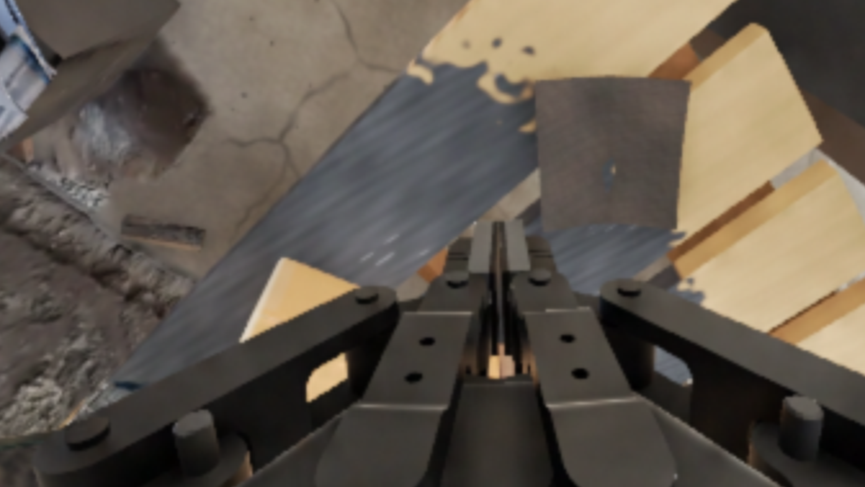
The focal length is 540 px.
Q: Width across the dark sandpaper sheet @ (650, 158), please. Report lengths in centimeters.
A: 7.8
